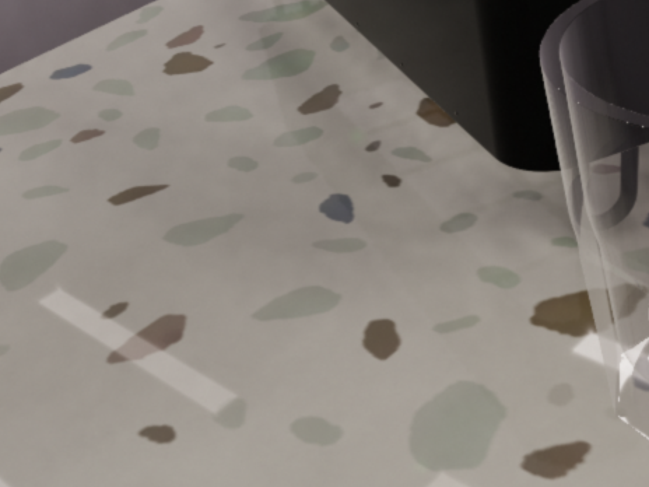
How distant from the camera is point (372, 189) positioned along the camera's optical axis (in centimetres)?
26.9

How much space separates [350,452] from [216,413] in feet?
0.11

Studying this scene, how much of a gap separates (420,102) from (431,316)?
4.23 inches

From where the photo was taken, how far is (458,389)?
7.78 inches

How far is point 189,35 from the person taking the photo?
0.39 meters

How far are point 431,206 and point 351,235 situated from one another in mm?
23

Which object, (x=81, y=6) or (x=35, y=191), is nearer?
(x=35, y=191)

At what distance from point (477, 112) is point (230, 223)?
80mm

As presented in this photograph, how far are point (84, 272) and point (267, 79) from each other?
11.2 centimetres

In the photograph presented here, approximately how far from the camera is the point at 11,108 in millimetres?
366

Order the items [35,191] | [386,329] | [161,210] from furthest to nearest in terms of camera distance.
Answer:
[35,191]
[161,210]
[386,329]

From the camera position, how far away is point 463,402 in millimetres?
194

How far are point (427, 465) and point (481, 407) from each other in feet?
0.06

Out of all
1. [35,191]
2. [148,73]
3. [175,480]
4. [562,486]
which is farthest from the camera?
[148,73]

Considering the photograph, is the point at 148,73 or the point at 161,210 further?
the point at 148,73

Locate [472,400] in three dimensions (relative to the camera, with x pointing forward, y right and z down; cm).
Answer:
(19.4, 3.0, 3.2)

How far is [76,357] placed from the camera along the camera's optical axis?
233 millimetres

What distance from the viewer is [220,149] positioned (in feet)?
1.01

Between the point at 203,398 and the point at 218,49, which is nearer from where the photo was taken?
the point at 203,398

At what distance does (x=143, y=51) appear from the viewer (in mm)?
389

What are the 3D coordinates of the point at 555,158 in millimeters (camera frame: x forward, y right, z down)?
(213, 51, -19)

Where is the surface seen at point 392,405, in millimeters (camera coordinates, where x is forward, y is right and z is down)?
(198, 14, 33)

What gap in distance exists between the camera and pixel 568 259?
0.741 feet
